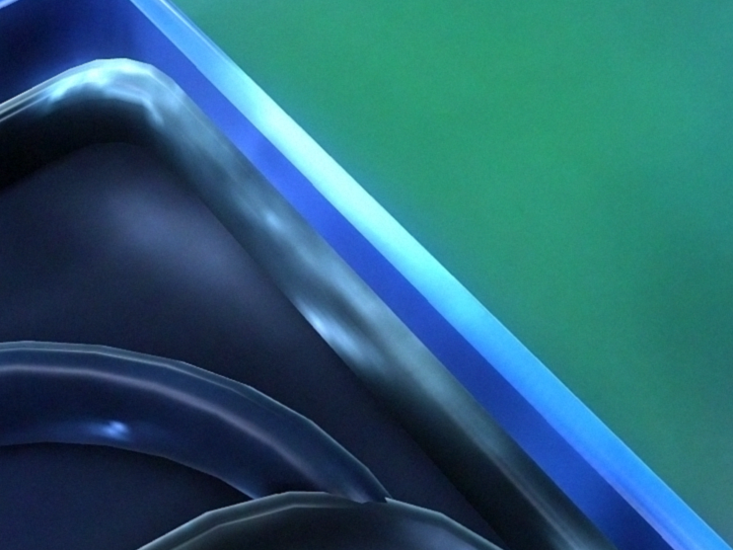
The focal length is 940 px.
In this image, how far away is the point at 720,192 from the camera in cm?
32.4

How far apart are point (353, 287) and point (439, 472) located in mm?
32

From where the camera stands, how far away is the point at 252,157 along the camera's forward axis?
0.261 m

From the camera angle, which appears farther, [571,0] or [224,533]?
[571,0]

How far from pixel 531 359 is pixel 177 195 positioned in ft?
0.297

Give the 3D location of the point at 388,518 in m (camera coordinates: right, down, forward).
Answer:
(0.003, 0.030, 0.116)

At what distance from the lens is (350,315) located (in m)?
0.149

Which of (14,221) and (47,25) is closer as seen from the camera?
(14,221)

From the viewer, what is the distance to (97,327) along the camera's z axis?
0.523 feet

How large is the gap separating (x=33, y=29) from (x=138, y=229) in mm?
147

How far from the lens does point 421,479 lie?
147mm

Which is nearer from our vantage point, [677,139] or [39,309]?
[39,309]

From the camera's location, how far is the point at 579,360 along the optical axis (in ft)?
0.943

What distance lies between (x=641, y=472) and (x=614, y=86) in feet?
0.613

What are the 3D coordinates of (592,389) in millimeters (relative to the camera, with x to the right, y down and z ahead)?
(67, 34, 282)

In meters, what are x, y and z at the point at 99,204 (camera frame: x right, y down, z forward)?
(-0.050, -0.013, 0.174)

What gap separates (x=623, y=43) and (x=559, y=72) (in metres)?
0.030

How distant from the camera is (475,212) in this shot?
12.47 inches

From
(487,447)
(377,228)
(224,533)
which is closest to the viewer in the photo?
(224,533)

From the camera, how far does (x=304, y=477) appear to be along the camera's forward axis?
0.121m

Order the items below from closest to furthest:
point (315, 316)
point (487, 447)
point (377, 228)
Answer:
point (487, 447) < point (315, 316) < point (377, 228)

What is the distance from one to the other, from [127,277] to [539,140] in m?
0.204

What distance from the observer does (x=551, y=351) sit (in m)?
0.289
